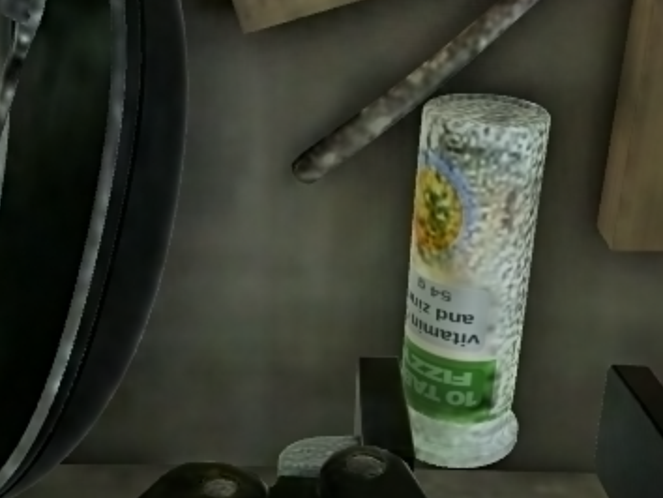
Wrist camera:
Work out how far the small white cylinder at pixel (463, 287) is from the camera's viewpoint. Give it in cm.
Roughly 21.9 cm from the viewpoint.

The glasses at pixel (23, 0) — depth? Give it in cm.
The glasses at pixel (23, 0) sits about 17.9 cm away.

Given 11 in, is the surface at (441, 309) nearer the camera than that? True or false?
true

